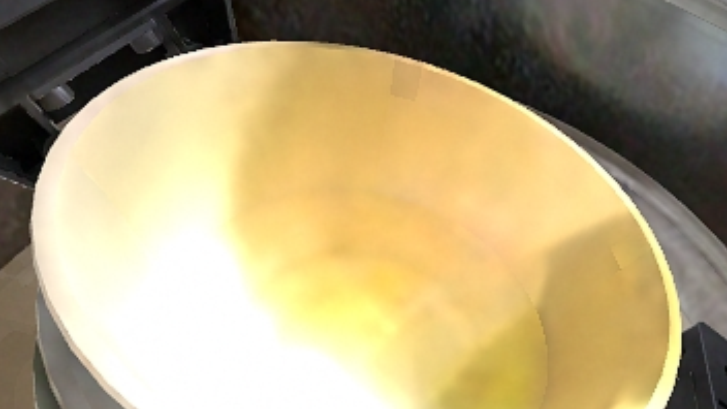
By my estimate, the spot at (193, 36) is 16.5 cm from the camera.
Of the spot at (614, 374) and the small yellowish bowl at pixel (335, 203), the one with the larger depth is the small yellowish bowl at pixel (335, 203).
Out of the spot at (60, 160) and the spot at (275, 294), the one further from the camera is the spot at (275, 294).
The depth of the spot at (699, 141) is 30.8 cm.
The vector from the small yellowish bowl at pixel (335, 203) to the spot at (60, 160) has a length of 7.1 cm.
The Euclidean distance from the spot at (275, 294) to the spot at (649, 17) measures 24.1 cm.
The spot at (649, 17) lies at roughly 29.2 cm from the camera.
The distance separating the spot at (193, 36) and the spot at (614, 374) is roughly 12.5 cm.
